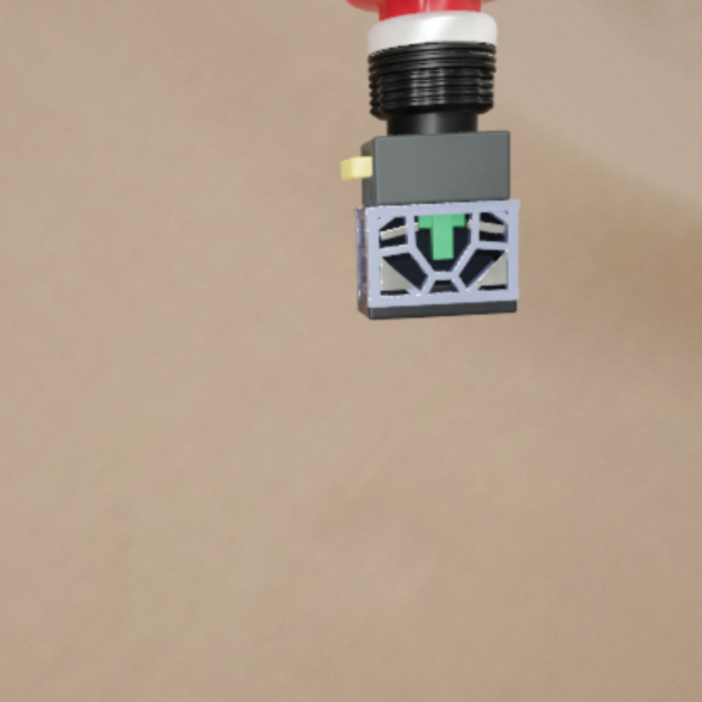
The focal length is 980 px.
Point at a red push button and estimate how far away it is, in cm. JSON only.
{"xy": [418, 204], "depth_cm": 22.2}
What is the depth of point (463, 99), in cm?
21.6
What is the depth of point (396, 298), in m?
0.226
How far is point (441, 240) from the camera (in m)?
0.224
